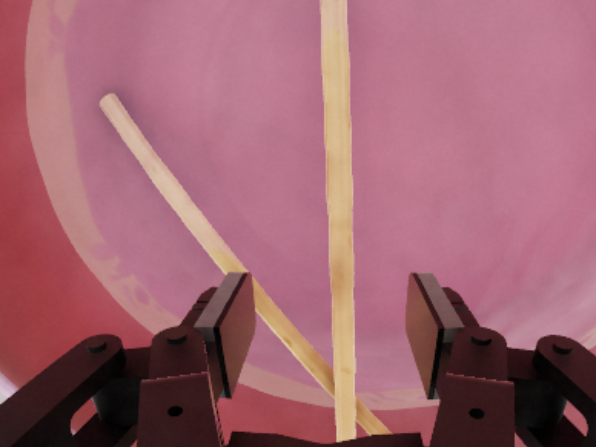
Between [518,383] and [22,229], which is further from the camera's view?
[22,229]

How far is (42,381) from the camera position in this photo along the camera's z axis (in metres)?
0.066

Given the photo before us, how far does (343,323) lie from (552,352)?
4.14 inches

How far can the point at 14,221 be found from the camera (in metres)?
0.167

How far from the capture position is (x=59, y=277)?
193 millimetres

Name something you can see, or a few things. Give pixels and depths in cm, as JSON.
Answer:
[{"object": "long pale stick", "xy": [295, 346], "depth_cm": 19.8}, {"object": "bamboo stick", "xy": [338, 168], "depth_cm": 14.9}]

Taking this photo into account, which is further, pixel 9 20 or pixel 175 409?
pixel 9 20

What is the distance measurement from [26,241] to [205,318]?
14.4cm

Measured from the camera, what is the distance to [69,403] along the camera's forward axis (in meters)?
0.063

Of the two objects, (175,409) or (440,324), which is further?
(440,324)

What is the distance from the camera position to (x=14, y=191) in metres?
0.165

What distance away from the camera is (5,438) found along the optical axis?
0.161 ft

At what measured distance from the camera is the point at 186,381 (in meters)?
0.062

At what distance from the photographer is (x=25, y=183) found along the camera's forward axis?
17.0cm

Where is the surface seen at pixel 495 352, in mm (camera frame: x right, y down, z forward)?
(41, 27, 72)

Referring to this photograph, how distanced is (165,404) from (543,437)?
0.079 m

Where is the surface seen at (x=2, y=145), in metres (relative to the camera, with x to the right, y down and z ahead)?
(-0.141, -0.038, 0.152)

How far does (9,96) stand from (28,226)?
0.219 ft
